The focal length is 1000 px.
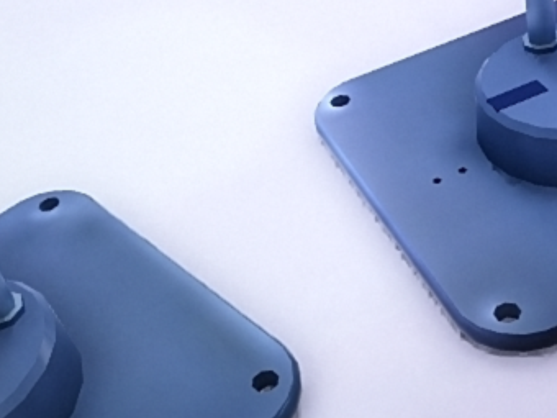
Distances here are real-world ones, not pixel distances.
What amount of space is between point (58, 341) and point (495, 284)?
0.054 m

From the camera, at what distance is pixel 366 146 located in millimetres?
150

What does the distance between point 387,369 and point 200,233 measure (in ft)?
0.131

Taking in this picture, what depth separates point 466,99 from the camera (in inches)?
6.05

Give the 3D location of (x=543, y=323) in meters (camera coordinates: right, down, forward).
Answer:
(0.031, 0.014, 0.117)

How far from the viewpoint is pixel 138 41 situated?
7.72 inches

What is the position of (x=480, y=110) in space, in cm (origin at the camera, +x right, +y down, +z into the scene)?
(2.8, -1.4, 13.9)

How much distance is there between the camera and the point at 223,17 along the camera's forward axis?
196 mm

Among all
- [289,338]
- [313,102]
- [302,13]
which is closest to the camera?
[289,338]

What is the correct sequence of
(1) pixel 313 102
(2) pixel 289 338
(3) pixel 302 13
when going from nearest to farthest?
(2) pixel 289 338 → (1) pixel 313 102 → (3) pixel 302 13

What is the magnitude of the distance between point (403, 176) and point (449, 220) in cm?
1.2

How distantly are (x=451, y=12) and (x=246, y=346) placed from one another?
8.4 cm

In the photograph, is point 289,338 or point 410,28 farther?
point 410,28

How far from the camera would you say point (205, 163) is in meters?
0.161

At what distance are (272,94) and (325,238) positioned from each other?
1.57 inches

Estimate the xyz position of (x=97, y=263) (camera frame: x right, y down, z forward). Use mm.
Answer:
(-25, 8, 143)

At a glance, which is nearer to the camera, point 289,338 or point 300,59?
point 289,338

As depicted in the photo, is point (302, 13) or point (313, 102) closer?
point (313, 102)

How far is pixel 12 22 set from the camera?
215 mm

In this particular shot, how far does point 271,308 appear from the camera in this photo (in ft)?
0.435

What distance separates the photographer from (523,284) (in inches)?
4.80

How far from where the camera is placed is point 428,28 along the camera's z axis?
6.96 inches

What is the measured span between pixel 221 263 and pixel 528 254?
43mm
